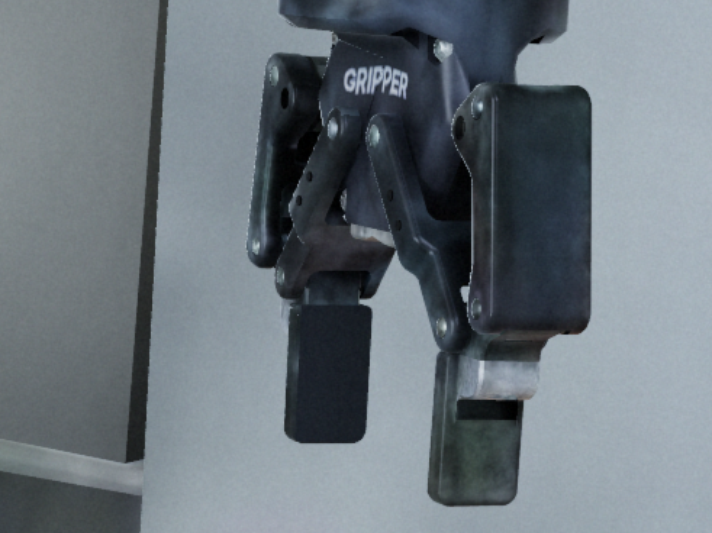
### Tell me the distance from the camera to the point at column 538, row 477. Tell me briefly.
2.75 meters, roughly.

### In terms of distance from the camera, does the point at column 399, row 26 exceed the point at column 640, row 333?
no

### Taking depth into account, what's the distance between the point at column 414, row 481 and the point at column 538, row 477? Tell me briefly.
Around 0.12 meters.

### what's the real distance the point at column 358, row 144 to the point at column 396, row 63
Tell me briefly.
roughly 0.03 meters

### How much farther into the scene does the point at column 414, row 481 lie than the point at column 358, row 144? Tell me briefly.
Estimated 1.99 meters.

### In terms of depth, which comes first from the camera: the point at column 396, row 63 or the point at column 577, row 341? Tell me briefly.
Pretty sure it's the point at column 396, row 63.

